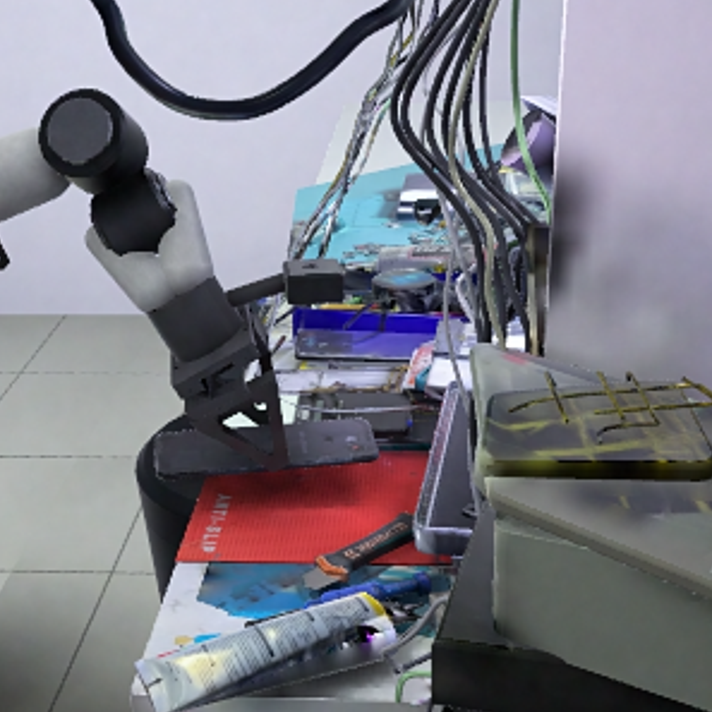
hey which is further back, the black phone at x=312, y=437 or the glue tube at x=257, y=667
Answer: The black phone.
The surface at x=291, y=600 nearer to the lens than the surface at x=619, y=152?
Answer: No.
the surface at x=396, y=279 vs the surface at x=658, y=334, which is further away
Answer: The surface at x=396, y=279.
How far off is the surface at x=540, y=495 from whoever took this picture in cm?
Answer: Roughly 51.2 cm.
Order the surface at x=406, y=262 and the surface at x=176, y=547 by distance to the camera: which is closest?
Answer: The surface at x=406, y=262.
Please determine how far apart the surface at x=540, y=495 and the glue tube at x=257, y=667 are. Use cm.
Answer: Roughly 27.4 cm.
